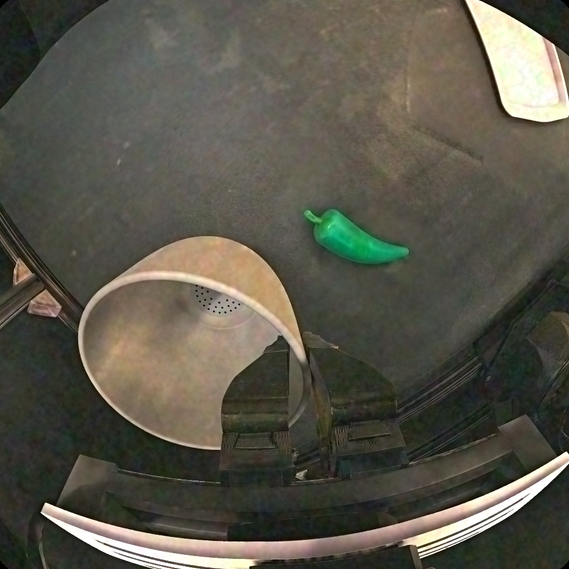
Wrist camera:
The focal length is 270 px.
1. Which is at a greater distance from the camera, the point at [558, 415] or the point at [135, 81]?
The point at [558, 415]
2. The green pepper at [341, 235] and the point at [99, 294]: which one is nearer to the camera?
The point at [99, 294]
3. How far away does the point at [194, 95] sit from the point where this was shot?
16.9 cm
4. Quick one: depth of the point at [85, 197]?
19.5 cm
